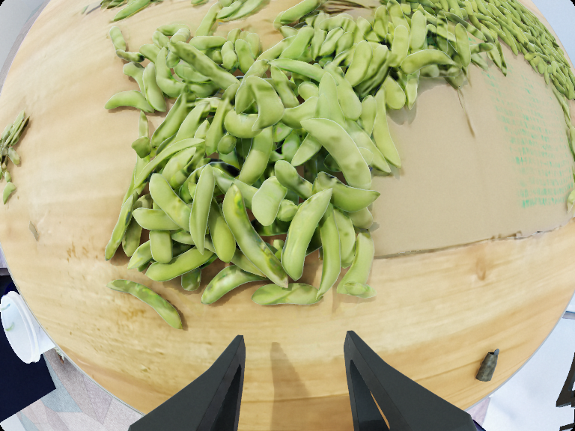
sensor-to-point at x=118, y=209 distance (centimeters): 15.8
the long pod located at x=279, y=277 depth (centimeters): 13.5
the point at x=213, y=315 distance from the point at x=451, y=119 (centimeters): 23.7
deeper of the point at x=140, y=211 and the point at x=443, y=156: point at x=443, y=156
estimated depth of the point at x=213, y=315 (centimeters): 15.3
